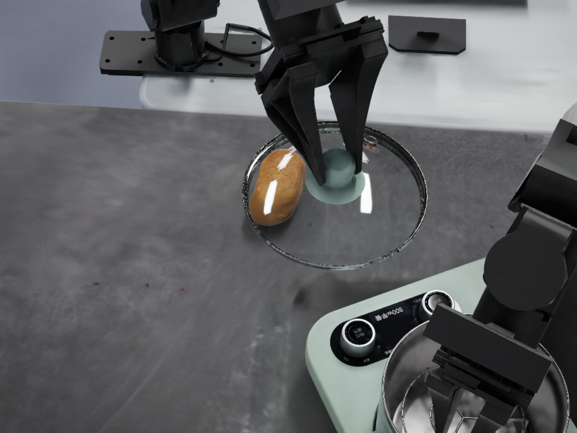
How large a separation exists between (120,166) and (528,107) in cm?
49.5

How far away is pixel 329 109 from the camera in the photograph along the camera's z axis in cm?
124.2

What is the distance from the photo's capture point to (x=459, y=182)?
3.868ft

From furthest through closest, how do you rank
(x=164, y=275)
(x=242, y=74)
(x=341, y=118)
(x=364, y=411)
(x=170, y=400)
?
(x=242, y=74) > (x=164, y=275) > (x=170, y=400) > (x=364, y=411) > (x=341, y=118)

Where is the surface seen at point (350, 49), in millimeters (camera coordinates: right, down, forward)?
(46, -124, 761)

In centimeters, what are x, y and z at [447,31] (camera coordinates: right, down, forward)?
(20.3, -23.6, 131.1)

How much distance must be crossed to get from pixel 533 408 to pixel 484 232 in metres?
0.26

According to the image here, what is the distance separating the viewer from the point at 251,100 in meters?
1.25

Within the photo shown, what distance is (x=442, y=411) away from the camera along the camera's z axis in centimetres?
83.3

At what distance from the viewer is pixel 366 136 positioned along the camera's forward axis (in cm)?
88.9

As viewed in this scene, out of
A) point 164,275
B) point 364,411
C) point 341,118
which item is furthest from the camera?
point 164,275

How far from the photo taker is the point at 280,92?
796mm

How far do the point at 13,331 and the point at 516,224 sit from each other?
54.0cm

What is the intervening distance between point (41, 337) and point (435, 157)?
19.34 inches

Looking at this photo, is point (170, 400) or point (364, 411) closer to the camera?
point (364, 411)

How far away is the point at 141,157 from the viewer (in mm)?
1192

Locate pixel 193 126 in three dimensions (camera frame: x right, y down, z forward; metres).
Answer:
(-0.113, -0.107, 1.223)

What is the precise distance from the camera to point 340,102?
32.70 inches

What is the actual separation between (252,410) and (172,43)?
470 mm

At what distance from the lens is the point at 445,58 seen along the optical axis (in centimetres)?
129.2

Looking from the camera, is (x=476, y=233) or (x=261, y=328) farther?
(x=476, y=233)

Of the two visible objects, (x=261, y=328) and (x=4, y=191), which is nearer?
(x=261, y=328)

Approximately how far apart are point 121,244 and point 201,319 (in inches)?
5.17
